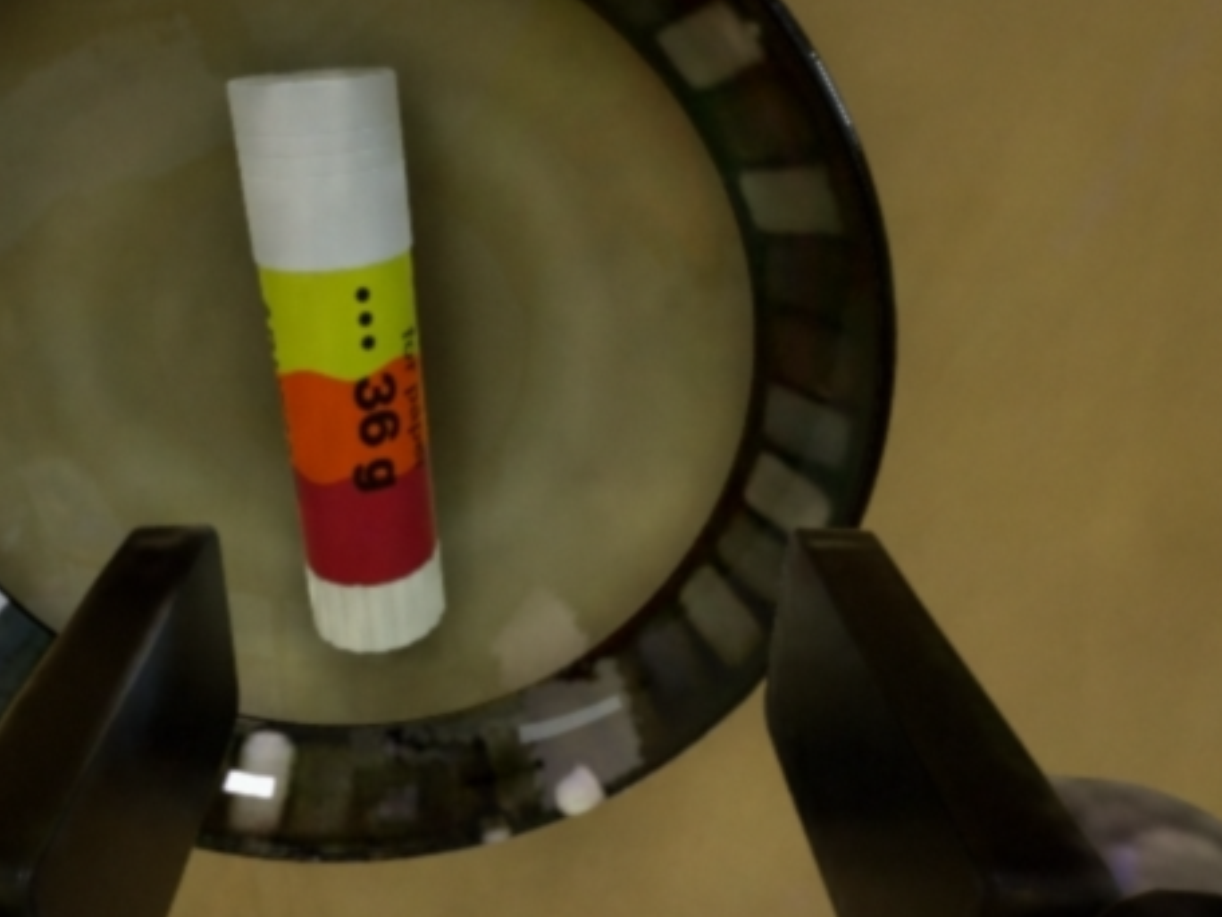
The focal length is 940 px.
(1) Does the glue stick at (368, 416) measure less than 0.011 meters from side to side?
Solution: No
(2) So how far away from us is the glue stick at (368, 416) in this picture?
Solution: 0.175 meters
